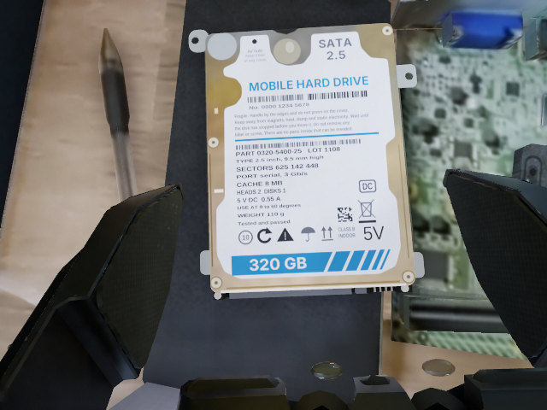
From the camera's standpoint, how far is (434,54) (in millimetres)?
163

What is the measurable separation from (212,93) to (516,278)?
108 mm

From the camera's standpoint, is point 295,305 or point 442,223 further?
point 442,223

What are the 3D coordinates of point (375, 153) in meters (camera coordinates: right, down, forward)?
(0.036, -0.018, 0.123)

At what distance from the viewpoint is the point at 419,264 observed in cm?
11.9

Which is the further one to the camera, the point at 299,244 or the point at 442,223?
the point at 442,223

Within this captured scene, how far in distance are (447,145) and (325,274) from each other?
8.8 cm

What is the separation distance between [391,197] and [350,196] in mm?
14

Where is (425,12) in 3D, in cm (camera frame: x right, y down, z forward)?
(6.7, -8.5, 15.4)

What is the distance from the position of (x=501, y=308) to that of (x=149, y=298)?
8.3 centimetres

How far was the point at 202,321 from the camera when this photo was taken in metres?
0.129

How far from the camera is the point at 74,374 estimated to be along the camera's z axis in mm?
63

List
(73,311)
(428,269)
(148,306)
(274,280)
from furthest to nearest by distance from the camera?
1. (428,269)
2. (274,280)
3. (148,306)
4. (73,311)

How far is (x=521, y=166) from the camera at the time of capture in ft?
0.481

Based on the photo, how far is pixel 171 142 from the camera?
138 mm

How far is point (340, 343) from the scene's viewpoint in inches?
4.94

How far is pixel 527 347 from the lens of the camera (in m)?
0.073
